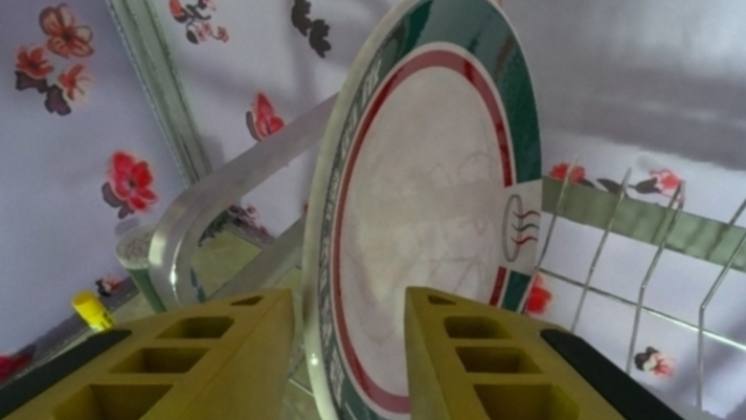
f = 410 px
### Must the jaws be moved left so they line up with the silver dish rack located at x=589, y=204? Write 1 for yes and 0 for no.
0

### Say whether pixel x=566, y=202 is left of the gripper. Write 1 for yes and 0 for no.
0

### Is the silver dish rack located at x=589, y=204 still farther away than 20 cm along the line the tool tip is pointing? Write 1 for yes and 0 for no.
0

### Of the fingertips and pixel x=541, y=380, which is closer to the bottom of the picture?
Pixel x=541, y=380.

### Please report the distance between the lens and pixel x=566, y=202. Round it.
28 cm.

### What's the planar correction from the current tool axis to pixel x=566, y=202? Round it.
14 cm right and 6 cm down.

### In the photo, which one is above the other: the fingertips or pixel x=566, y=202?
Pixel x=566, y=202.

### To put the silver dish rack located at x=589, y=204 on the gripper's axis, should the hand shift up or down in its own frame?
Down.

